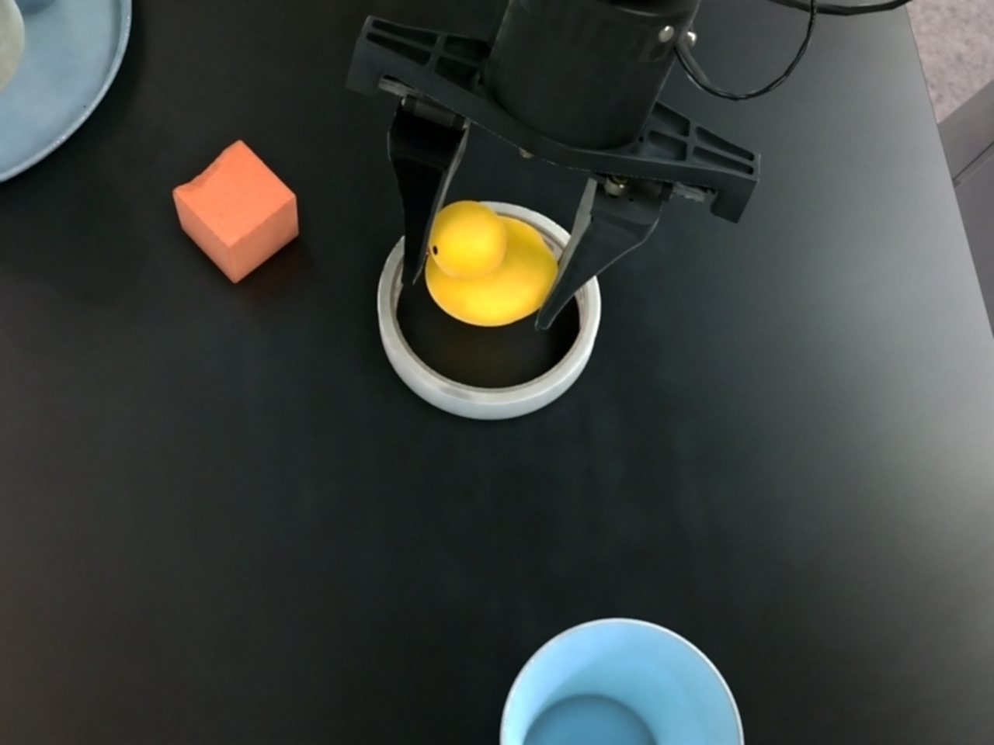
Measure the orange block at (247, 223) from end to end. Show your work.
Actual span ≈ 4.4 cm
Endpoints: (205, 170), (272, 254)
Apparent span = √((272 − 205)² + (254 − 170)²) = 107 px
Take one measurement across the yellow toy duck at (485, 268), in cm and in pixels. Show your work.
Actual span ≈ 4.5 cm
Endpoints: (462, 320), (509, 217)
Apparent span = √((509 − 462)² + (320 − 217)²) = 113 px
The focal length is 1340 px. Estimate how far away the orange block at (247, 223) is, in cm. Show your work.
Distance = focal length × actual span ÷ apparent span = 1340 × 4.4 ÷ 107 = 55.1 cm
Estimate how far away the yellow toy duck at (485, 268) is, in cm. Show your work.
Distance = focal length × actual span ÷ apparent span = 1340 × 4.5 ÷ 113 = 53.4 cm
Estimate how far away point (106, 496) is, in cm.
51.5
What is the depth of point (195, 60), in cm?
59.0
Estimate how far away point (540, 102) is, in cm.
42.5
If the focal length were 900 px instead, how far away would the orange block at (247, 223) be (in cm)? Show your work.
Distance = focal length × actual span ÷ apparent span = 900 × 4.4 ÷ 107 = 37.0 cm
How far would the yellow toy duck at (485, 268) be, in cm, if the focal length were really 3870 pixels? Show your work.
Distance = focal length × actual span ÷ apparent span = 3870 × 4.5 ÷ 113 = 154.1 cm
